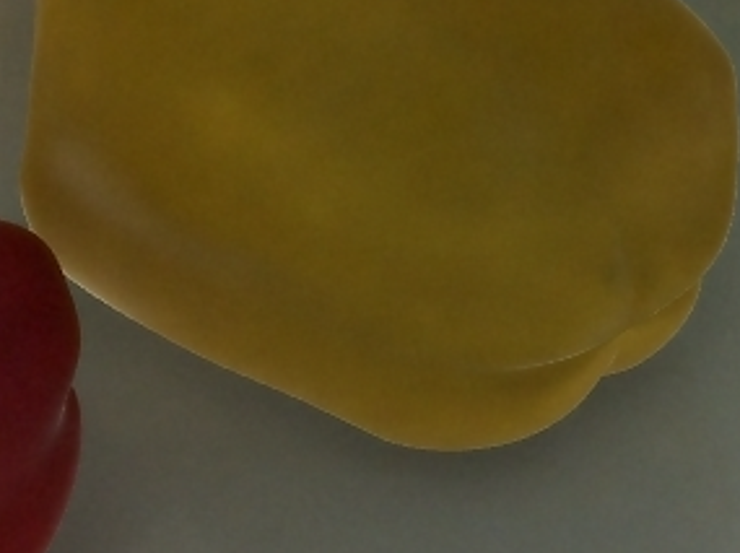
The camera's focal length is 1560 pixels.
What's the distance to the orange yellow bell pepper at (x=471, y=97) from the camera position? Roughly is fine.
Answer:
17 cm
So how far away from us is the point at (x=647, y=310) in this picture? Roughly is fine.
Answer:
18 cm
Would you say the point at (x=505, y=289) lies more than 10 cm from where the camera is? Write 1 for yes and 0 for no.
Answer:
1
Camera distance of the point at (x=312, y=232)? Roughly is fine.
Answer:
17 cm
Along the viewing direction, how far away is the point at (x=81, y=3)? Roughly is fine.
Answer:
19 cm
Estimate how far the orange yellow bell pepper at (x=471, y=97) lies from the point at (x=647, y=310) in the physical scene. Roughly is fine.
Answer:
3 cm
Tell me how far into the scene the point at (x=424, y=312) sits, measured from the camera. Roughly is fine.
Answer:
17 cm
